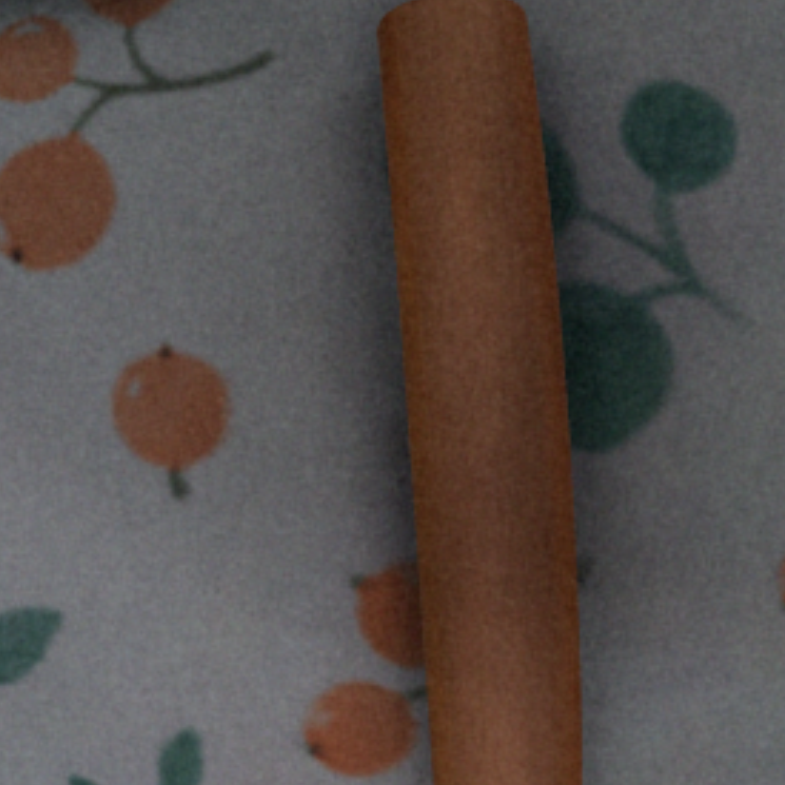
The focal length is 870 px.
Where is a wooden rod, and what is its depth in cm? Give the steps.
Position in the image: (483, 749)
Edge pixels: (420, 589), (575, 578)
Apparent size = √((575 − 420)² + (589 − 578)²) = 155 px
Physical size ≈ 2.6 cm
Distance from the camera = focal length × physical size / apparent size = 870 × 2.6 / 155 = 14.6 cm
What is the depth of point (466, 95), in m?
0.128
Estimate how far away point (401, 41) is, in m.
0.132
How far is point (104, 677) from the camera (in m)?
0.168
